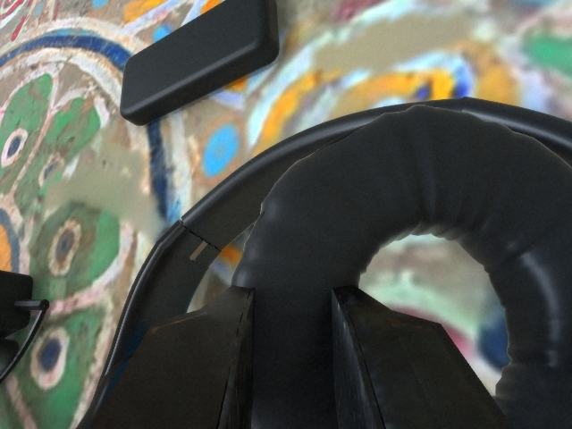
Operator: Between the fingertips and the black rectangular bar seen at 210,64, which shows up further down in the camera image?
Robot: The fingertips.
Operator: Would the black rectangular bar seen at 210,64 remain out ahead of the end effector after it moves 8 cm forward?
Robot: Yes.
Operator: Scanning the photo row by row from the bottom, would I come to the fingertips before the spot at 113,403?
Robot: No.
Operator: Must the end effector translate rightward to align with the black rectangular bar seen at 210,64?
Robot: No.
